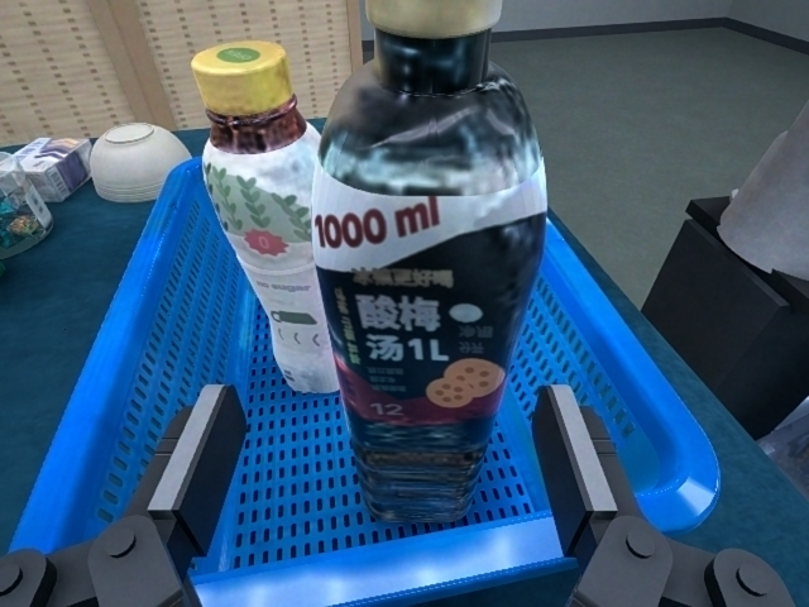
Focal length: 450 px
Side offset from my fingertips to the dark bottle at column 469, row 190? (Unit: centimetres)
Right 2.0 centimetres
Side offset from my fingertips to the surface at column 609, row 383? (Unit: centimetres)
Right 10.7 centimetres
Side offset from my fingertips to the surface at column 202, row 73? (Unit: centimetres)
Left 7.6 centimetres
